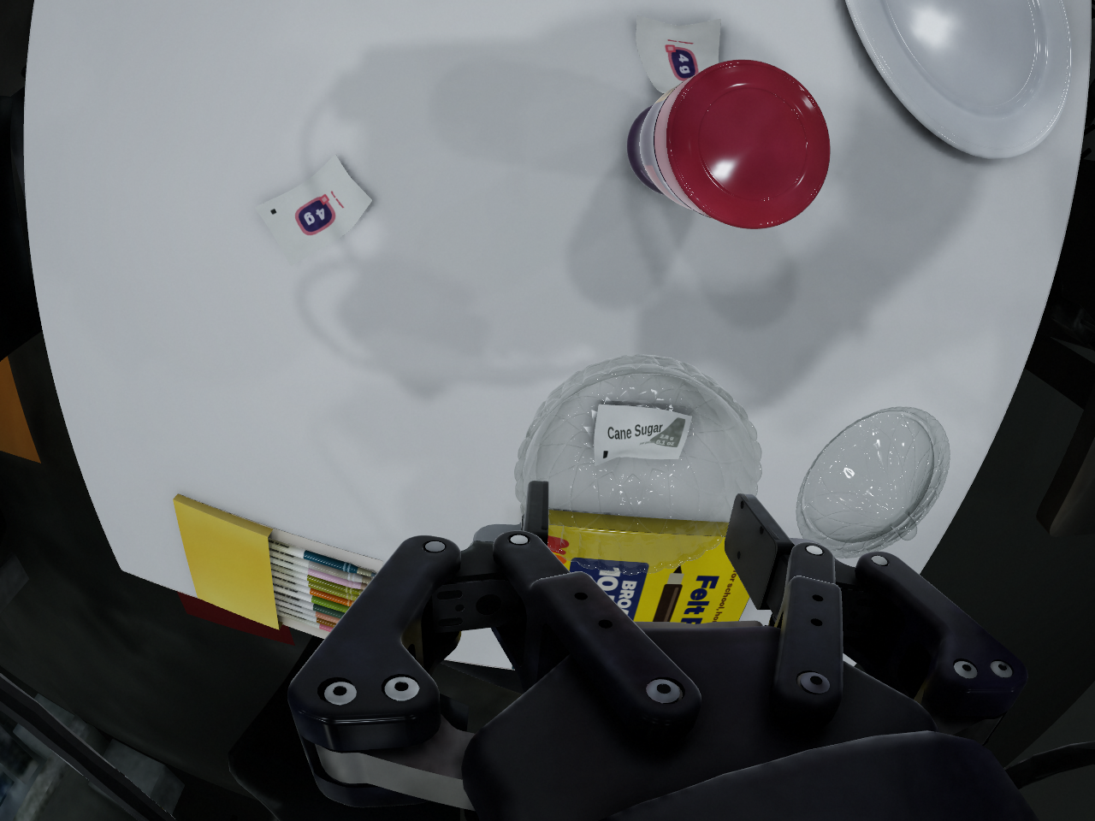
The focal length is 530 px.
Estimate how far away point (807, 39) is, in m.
0.198
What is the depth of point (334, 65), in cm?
21.6
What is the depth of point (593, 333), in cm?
27.9
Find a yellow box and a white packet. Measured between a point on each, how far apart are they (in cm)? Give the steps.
Yellow box: pixel (222, 540), depth ≈ 35.6 cm
White packet: pixel (660, 436), depth ≈ 29.3 cm
Gap across the image ≈ 33.3 cm
Depth gap = 35.6 - 29.3 = 6.3 cm
Distance = √(gap across the image² + depth gap²) = √(33.3² + 6.3²) = 33.9 cm
